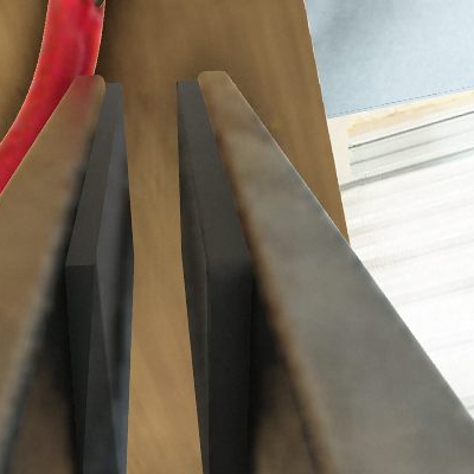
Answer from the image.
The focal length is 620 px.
Does the direction the gripper faces take it within 5.1 cm of the surface at <74, 29>? Write 1 for yes and 0 for no.
1
How much farther forward along the approach axis is the surface at <74, 29> than the fingertips? Answer in centimeters.
About 0.9 cm along the axis.
